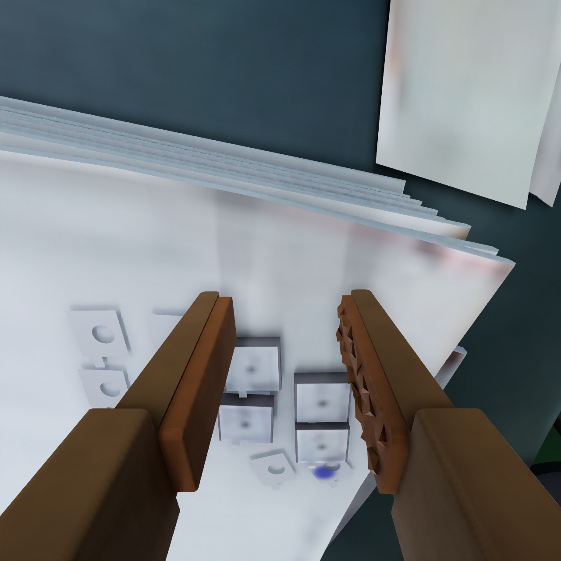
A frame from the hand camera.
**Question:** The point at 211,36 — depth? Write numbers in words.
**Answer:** ten centimetres

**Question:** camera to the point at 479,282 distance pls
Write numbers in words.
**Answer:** eight centimetres

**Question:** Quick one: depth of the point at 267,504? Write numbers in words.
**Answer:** twelve centimetres

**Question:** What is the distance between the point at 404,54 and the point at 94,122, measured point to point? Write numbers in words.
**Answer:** twelve centimetres

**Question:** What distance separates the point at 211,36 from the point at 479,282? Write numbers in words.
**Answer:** twelve centimetres

